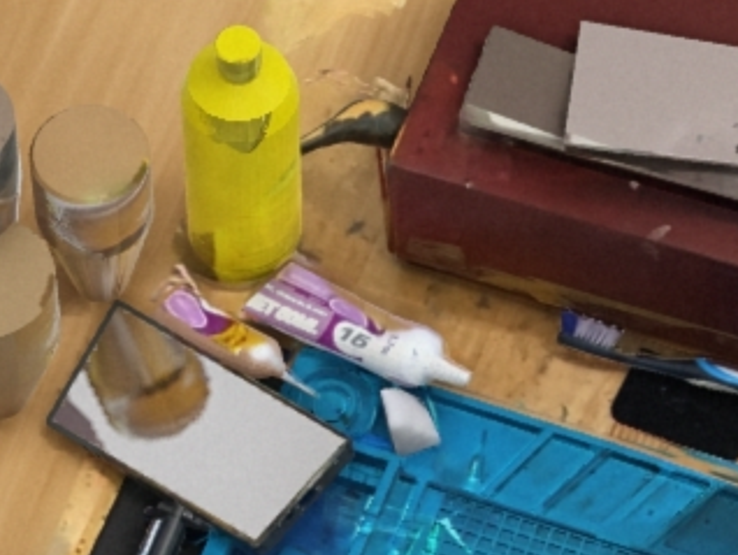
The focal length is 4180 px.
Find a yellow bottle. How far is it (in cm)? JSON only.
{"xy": [219, 140], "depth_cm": 198.4}
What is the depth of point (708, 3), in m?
2.07
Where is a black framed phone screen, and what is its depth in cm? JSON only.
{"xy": [212, 414], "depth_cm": 202.4}
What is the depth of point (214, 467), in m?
2.01
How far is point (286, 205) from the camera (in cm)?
204.8
